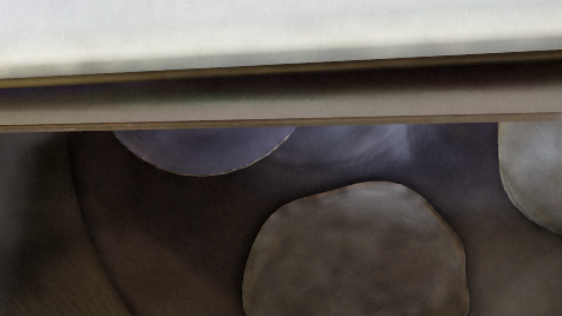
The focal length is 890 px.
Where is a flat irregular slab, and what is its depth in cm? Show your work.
Pixel: (350, 262)
Edge pixels: (244, 307), (463, 249)
Apparent size = √((463 - 244)² + (307 - 249)²) = 227 px
Real size ≈ 14.1 cm
Depth = focal length · real size / apparent size = 890 · 14.1 / 227 = 55.3 cm
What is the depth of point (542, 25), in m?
0.186
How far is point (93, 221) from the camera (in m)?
0.608
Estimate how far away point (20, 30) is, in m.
0.211
